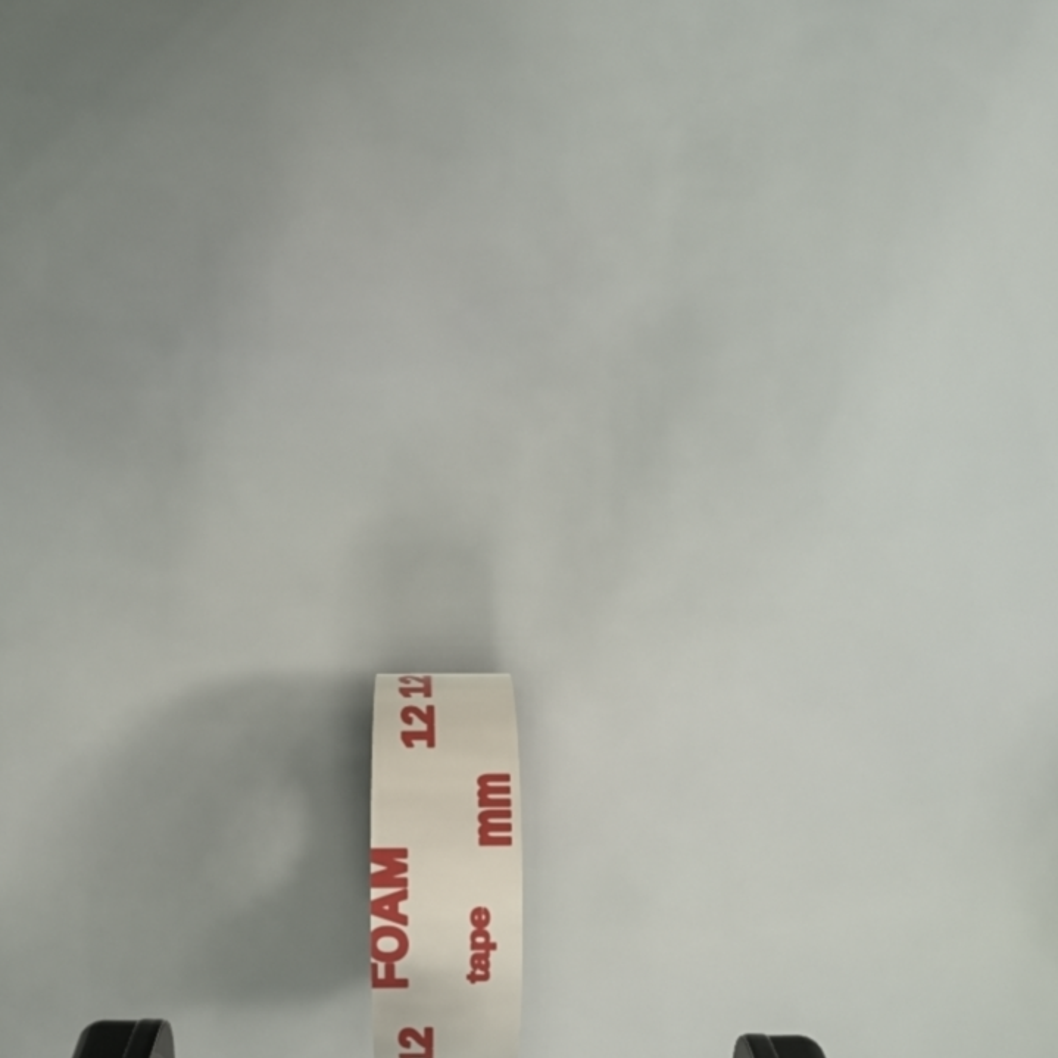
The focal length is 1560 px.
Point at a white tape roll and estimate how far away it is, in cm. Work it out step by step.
Position in the image: (439, 854)
Opposite edges: (371, 874), (522, 874)
Span in pixels = 522 − 371 = 151 px
True span ≈ 1.6 cm
Distance = focal length × true span ÷ span in pixels = 1560 × 1.6 ÷ 151 = 16.5 cm
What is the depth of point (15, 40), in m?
0.18
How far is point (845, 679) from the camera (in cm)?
20.2
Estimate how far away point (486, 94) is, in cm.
18.1
